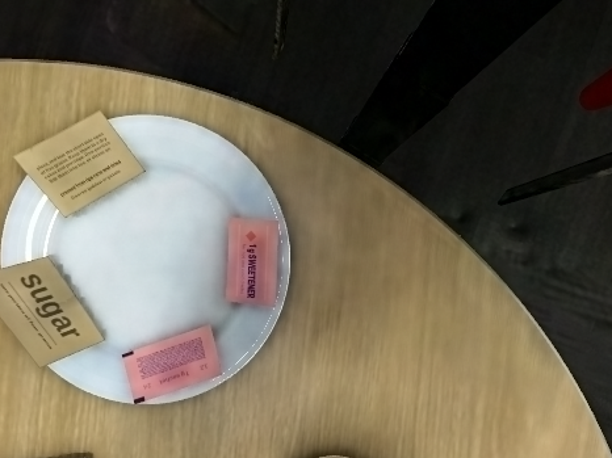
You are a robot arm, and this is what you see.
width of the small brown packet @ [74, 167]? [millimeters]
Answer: Best guess: 62 millimeters.
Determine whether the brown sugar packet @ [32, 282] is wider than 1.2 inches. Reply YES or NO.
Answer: YES
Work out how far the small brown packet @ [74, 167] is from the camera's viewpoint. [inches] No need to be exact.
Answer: Somewhere near 10 inches.
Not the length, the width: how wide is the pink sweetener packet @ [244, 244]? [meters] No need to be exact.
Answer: 0.03 meters
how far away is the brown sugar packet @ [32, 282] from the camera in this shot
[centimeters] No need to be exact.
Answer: Roughly 25 centimeters from the viewpoint.
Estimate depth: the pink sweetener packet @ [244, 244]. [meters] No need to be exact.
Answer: About 0.25 meters from the camera.
